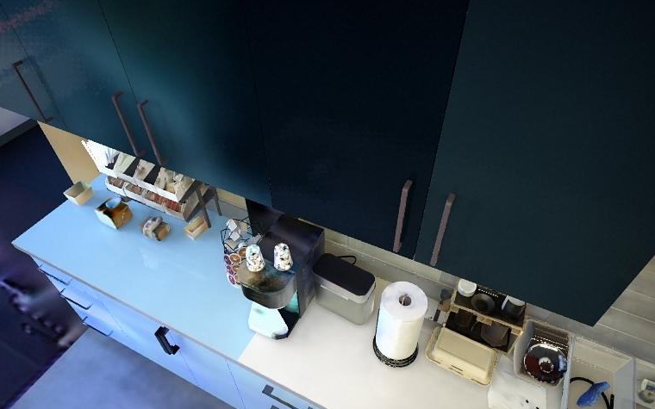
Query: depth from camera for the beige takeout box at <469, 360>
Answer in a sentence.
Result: From the look of it, the beige takeout box at <469, 360> is 1.52 m from the camera.
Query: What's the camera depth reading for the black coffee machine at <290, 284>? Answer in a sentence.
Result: From the look of it, the black coffee machine at <290, 284> is 1.47 m from the camera.
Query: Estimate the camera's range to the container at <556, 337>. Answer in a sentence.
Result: In camera coordinates, the container at <556, 337> has a depth of 1.44 m.
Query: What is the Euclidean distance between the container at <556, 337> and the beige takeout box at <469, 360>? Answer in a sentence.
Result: The estimated distance from the beige takeout box at <469, 360> to the container at <556, 337> is 0.30 m.
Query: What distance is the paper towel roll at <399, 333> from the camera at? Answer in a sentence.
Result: Seen from the camera, the paper towel roll at <399, 333> lies at a depth of 1.41 m.
